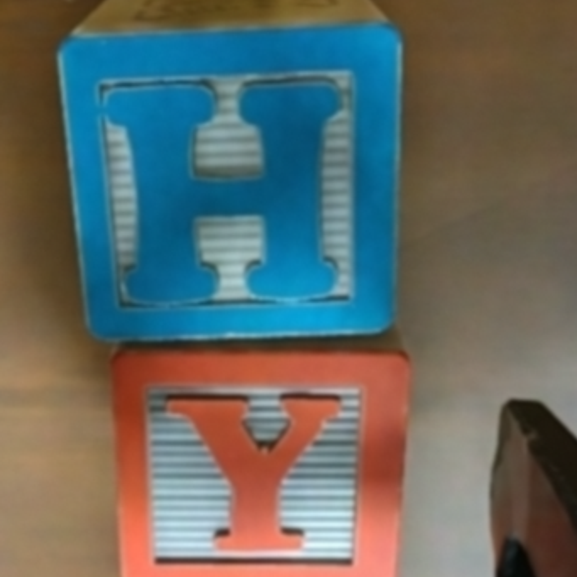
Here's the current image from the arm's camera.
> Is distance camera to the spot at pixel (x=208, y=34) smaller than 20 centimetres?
Yes
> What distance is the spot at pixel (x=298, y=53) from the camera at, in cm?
8.6
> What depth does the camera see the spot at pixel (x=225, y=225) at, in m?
0.093
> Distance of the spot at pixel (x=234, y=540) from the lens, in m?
0.106
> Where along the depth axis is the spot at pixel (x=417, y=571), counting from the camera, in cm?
14.6
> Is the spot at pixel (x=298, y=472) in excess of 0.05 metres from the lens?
Yes
